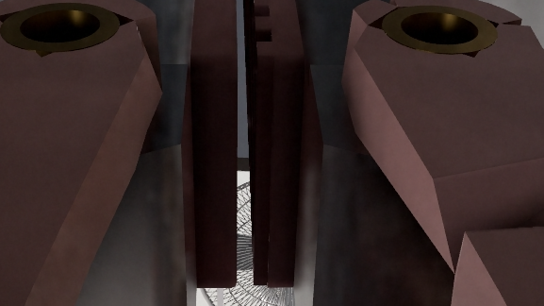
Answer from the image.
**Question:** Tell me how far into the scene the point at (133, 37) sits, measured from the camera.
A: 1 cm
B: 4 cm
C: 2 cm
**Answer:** B

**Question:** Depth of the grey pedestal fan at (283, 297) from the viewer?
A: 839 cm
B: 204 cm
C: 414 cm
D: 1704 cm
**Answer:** B

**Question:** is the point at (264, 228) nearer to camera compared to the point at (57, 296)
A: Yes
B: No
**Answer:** B

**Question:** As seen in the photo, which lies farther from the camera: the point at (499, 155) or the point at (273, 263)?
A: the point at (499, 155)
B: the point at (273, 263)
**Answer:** B

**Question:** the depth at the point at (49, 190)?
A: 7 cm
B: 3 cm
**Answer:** B

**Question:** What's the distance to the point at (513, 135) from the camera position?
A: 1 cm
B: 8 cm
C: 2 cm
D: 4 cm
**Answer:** D

